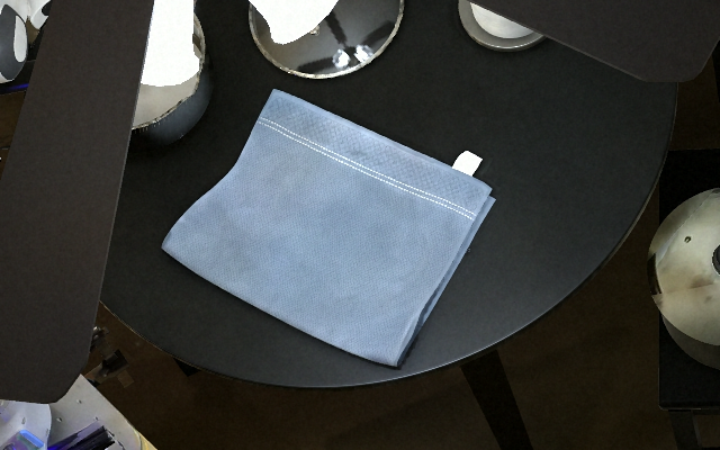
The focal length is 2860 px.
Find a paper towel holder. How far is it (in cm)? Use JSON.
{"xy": [468, 12], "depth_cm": 453.0}
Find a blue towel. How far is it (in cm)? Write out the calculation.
Location: (323, 242)
Edge pixels: (278, 318), (376, 132)
Size in pixels = √((376 - 278)² + (318 - 132)²) = 210 px
Real size ≈ 33.7 cm
Depth = focal length · real size / size in pixels = 2860 · 33.7 / 210 = 459.0 cm
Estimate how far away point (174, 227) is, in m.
4.47
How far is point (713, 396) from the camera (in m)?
4.52
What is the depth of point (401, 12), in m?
4.55
